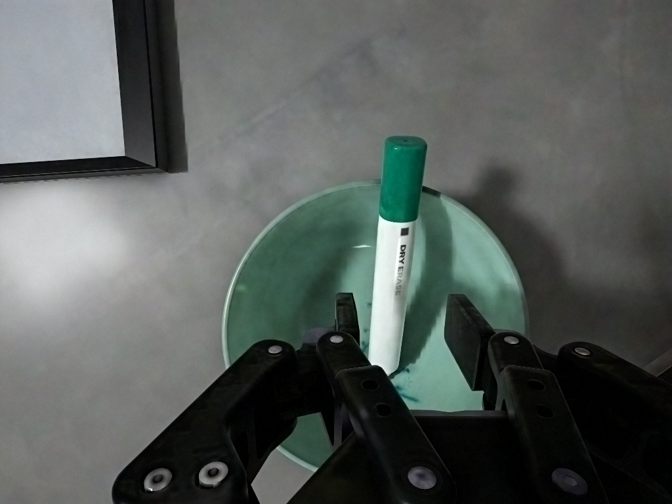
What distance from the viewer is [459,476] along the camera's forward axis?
0.078 metres

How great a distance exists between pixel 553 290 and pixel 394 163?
0.569ft

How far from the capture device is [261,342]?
0.119 meters

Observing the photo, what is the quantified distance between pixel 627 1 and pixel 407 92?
0.520 ft

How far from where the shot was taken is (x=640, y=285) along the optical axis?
273mm

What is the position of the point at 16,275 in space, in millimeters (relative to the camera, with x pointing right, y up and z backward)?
(-210, -16, -264)

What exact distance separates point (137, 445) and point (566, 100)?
0.369 metres

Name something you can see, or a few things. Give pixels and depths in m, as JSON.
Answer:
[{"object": "white marker", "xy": [399, 254], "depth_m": 0.191}]

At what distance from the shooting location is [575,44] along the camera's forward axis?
266 millimetres

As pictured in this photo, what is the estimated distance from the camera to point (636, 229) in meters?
0.272

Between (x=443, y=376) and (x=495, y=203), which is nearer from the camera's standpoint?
(x=443, y=376)

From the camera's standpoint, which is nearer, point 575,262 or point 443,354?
point 443,354

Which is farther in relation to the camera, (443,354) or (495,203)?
(495,203)

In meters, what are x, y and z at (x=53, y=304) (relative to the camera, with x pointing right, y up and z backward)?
(-0.187, -0.035, -0.265)

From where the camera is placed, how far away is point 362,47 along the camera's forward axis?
263 mm

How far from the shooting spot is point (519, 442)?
0.081 meters

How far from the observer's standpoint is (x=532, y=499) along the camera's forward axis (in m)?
0.070

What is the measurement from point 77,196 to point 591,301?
0.351m
